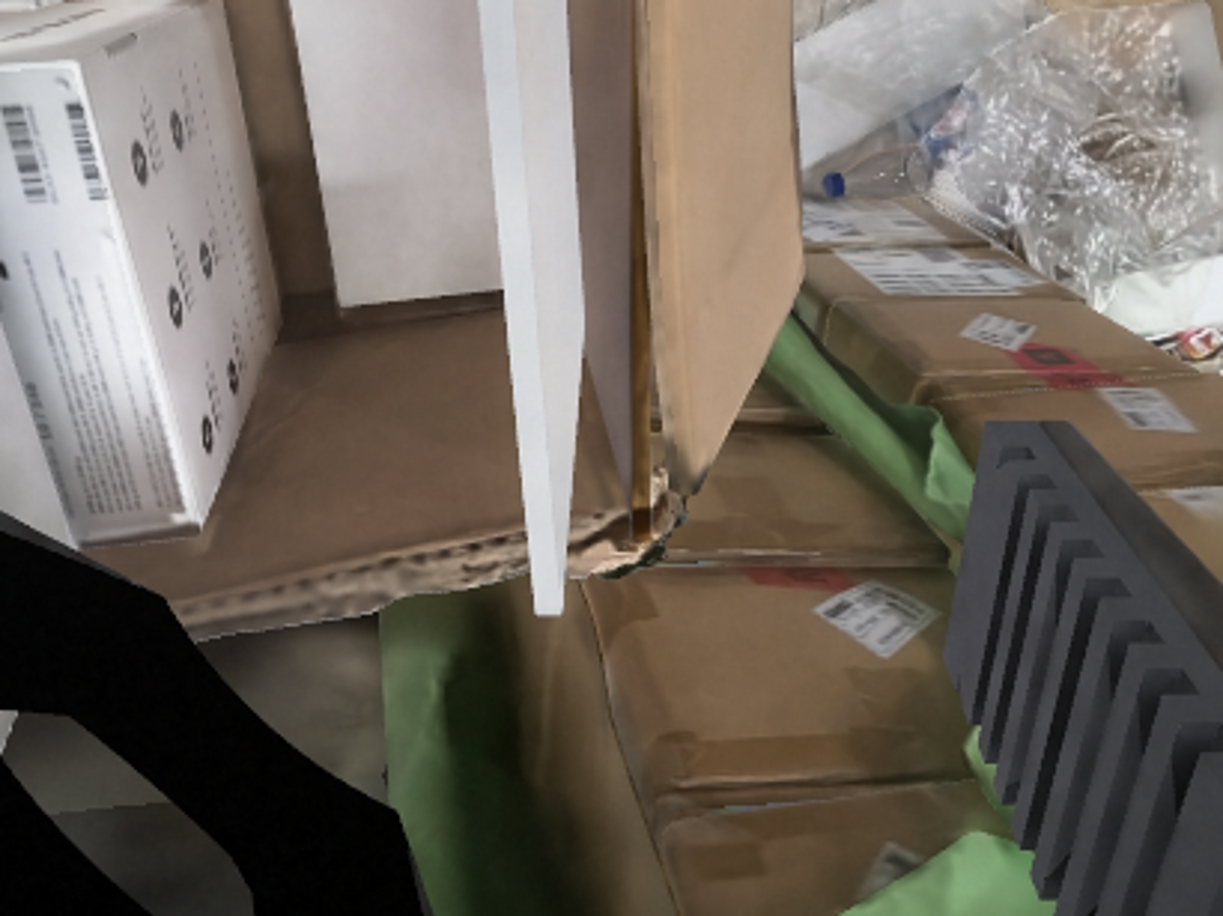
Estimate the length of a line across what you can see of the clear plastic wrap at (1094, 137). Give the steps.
Physical size ≈ 31.3 cm
Endpoints: (1014, 36), (1172, 235)
Apparent size = sqrt((1172 - 1014)^2 + (235 - 36)^2) = 254 px
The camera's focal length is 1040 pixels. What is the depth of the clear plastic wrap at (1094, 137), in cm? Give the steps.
Depth = focal length * physical size / apparent size = 1040 * 31.3 / 254 = 128.2 cm
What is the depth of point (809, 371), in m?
0.907
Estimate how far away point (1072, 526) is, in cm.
6.8
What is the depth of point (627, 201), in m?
0.265
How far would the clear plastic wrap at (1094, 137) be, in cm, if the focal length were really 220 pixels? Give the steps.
Depth = focal length * physical size / apparent size = 220 * 31.3 / 254 = 27.1 cm
